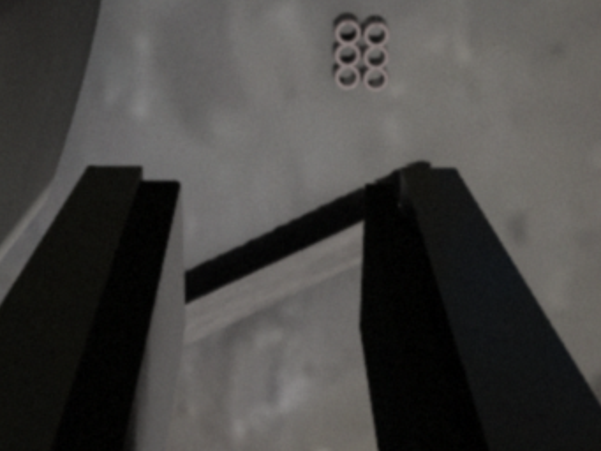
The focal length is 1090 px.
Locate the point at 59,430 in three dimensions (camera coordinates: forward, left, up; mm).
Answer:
(50, 11, -9)

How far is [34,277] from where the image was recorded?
0.064 metres

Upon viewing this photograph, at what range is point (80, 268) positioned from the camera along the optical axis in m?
0.065

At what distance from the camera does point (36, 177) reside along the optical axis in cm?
15.5

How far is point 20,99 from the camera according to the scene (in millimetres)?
130

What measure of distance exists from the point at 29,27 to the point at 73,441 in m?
0.086

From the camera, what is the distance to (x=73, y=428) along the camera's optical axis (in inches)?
1.97

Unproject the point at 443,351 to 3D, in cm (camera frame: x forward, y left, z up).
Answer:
(6.1, -0.8, -0.7)

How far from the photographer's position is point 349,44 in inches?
6.43

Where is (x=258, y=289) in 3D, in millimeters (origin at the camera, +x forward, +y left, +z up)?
(173, 7, -10)

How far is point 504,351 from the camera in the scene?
0.185 ft

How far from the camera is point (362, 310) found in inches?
3.25

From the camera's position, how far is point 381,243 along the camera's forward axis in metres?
0.070
